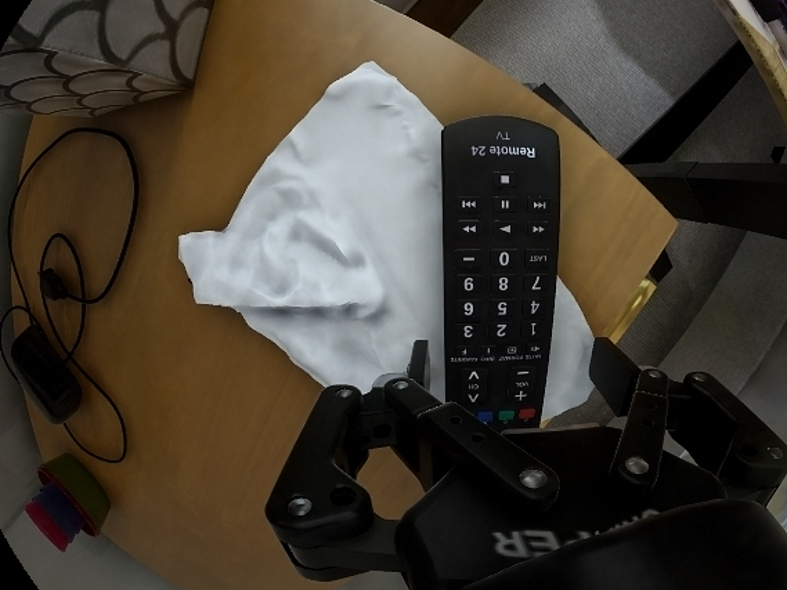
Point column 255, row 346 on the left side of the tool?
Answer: Yes
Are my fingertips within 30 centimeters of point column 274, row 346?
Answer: Yes
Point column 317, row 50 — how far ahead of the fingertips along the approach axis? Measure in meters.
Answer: Around 0.007 meters forward.
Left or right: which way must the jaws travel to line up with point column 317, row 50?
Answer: My answer: left.
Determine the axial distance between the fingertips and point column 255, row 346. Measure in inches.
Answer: Close to 0.2 inches.
